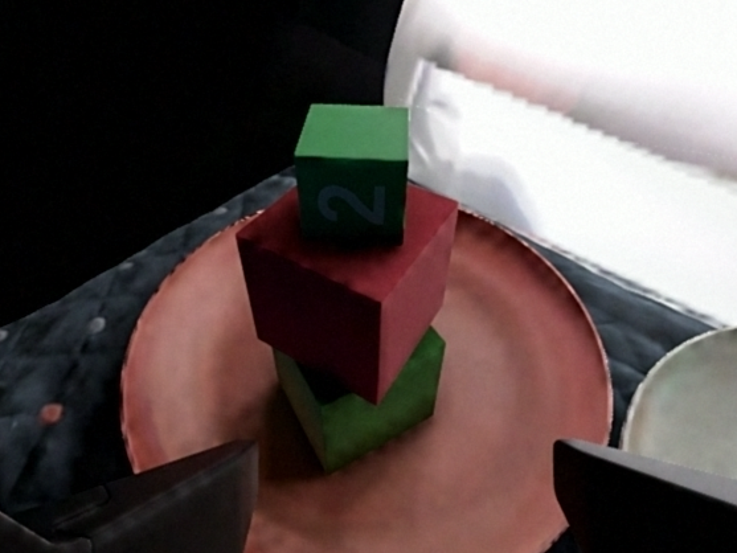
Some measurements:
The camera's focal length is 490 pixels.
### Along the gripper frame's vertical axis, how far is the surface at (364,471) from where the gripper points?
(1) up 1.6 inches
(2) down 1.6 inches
(2) down 1.6 inches

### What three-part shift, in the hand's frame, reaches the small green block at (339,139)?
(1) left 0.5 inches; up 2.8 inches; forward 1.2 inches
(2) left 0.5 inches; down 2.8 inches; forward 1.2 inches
(1) left 0.5 inches; up 2.8 inches; forward 1.2 inches

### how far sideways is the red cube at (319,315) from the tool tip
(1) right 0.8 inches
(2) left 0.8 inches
(2) left 0.8 inches

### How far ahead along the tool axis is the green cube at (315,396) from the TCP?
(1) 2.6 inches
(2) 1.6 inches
(1) 2.6 inches

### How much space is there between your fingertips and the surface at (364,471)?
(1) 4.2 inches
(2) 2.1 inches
(1) 4.2 inches

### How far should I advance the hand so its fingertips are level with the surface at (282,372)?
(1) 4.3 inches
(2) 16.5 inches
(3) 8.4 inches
(1) 4.3 inches

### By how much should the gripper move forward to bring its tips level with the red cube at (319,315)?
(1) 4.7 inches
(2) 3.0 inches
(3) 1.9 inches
(3) 1.9 inches

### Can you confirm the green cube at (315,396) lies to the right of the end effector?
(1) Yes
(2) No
(2) No

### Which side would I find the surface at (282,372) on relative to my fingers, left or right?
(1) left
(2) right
(1) left

